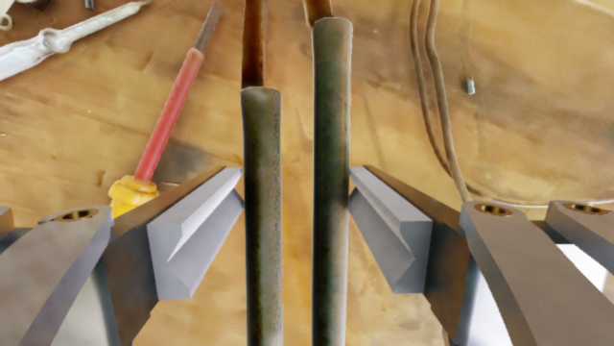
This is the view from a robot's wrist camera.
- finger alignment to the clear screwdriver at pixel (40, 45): 0.150 metres left / 0.073 metres up.
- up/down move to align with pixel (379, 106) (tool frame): 0.039 metres up.
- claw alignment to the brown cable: 0.077 metres right / 0.033 metres up.
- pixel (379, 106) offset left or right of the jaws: 0.056 metres right.
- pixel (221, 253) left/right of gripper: Left.
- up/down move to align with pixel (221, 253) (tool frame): 0.057 metres down.
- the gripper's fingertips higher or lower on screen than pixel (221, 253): Higher.
